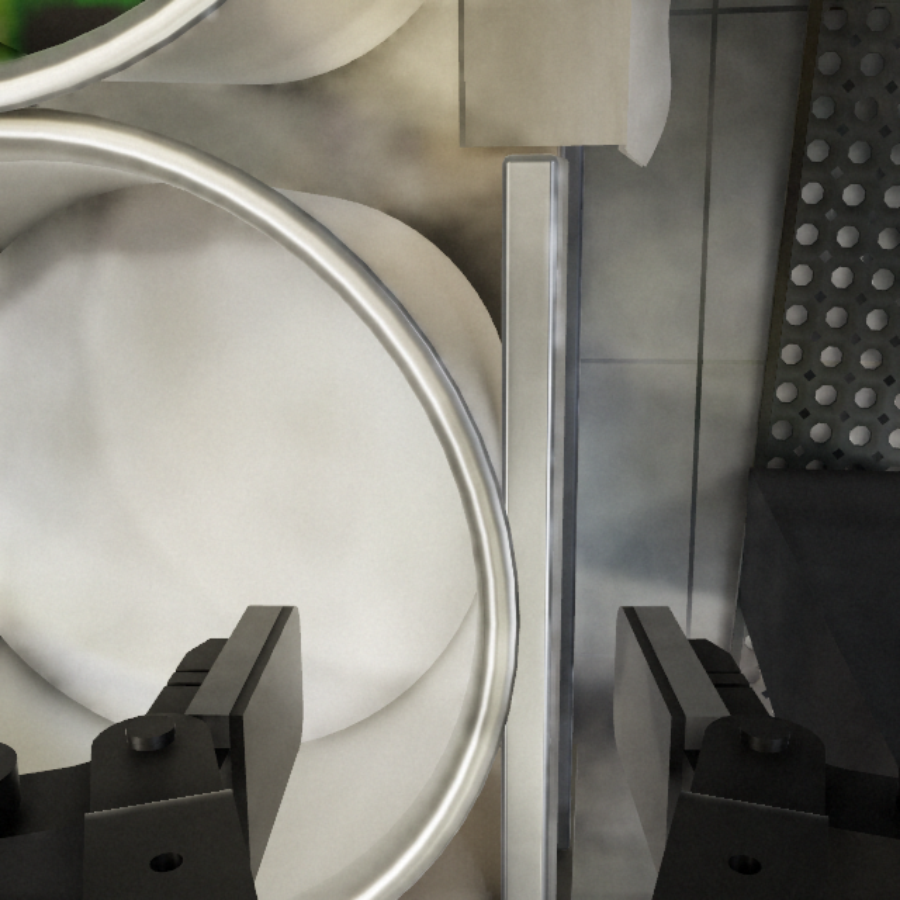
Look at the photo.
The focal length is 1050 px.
Which of the surface at (103, 339) and the surface at (422, 474) sits nearer to my fingertips?
[A] the surface at (422, 474)
[B] the surface at (103, 339)
-> A
Looking at this frame, should the TCP go left to align with the surface at (322, 508)?
[A] No
[B] Yes
-> B
How far does the TCP still need to travel forward to reach the level of the surface at (322, 508)?
[A] 1.7 centimeters
[B] 3.2 centimeters
-> B
How should the TCP move vertically in its camera image, up or down, to point straight at the surface at (322, 508)?
[A] down
[B] up
-> B
